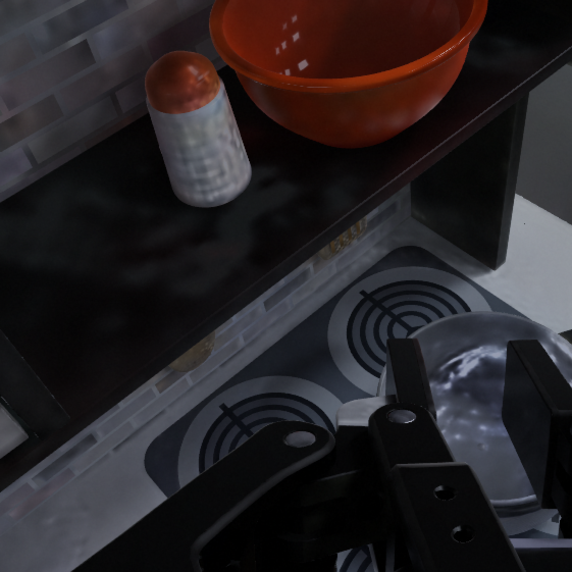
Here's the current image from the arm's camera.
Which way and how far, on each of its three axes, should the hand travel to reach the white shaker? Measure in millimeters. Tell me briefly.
Estimate: 77 mm left, 52 mm up and 126 mm forward.
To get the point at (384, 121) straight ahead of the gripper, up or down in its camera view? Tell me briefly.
Up in the wrist-cam view.
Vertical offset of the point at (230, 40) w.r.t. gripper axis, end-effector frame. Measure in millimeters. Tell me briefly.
Looks like 77 mm up.
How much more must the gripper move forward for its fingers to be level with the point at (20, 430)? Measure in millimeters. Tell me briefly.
It's 58 mm.
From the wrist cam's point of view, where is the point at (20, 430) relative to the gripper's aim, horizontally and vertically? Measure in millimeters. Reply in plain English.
Needs 131 mm left and 45 mm down to point at the point at (20, 430).
